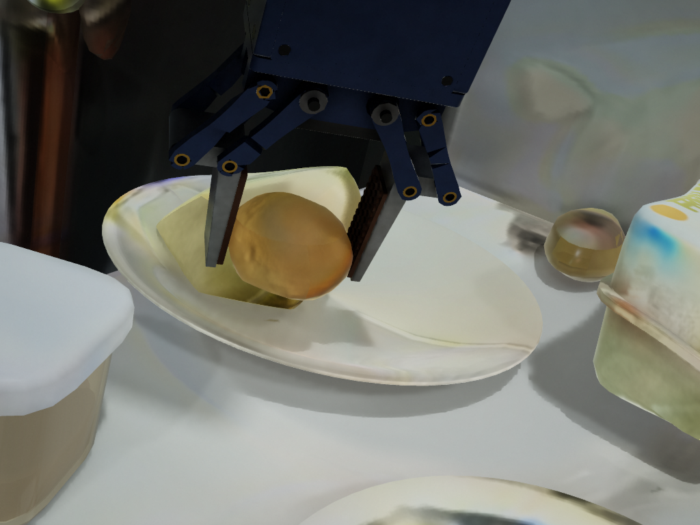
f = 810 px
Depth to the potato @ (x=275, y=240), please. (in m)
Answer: 0.345
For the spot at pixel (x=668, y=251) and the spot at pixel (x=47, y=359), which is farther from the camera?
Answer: spot at pixel (x=668, y=251)
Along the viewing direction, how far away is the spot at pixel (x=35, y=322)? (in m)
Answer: 0.257
